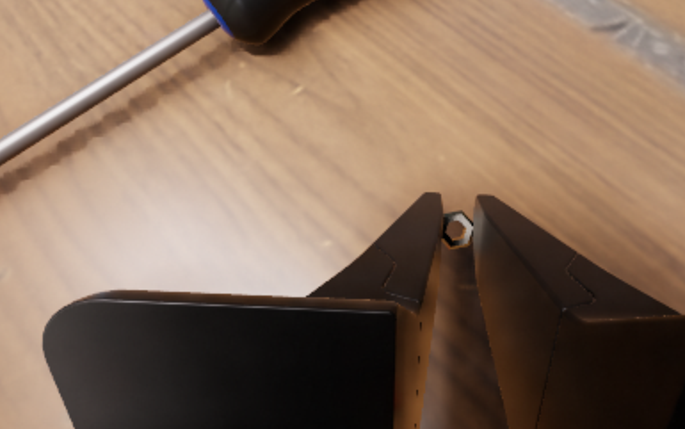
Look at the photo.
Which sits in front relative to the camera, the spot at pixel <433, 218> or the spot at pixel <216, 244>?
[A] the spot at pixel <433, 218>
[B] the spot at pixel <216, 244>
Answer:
[A]
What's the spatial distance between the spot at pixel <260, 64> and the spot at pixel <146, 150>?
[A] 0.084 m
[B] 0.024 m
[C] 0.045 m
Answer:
[C]
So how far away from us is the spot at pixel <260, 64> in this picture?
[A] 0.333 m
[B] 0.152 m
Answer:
[B]
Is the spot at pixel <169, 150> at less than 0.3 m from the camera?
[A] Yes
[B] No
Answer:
[A]
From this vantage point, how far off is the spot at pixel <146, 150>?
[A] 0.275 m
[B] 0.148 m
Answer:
[B]
